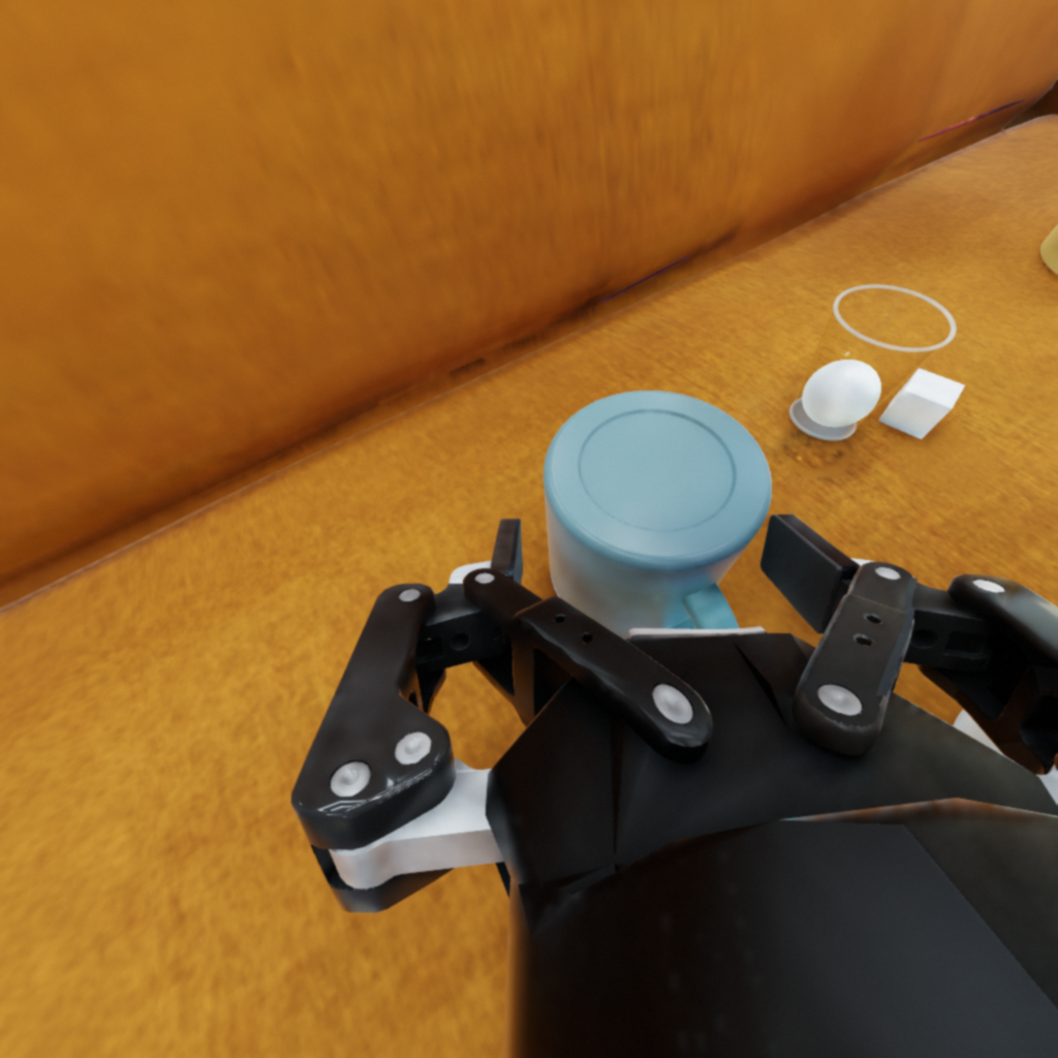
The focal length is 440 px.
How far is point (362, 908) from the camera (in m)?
0.071
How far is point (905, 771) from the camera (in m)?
0.064
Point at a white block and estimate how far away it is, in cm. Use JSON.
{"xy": [908, 408], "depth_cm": 25.4}
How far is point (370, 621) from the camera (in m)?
0.099
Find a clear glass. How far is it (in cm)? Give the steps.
Pixel: (897, 340)
Opposite edges: (828, 322), (894, 391)
Size in the image = √((894 − 828)² + (391 − 322)²) = 95 px
Actual size ≈ 4.9 cm
Depth = focal length × actual size / size in the image = 440 × 4.9 / 95 = 22.7 cm
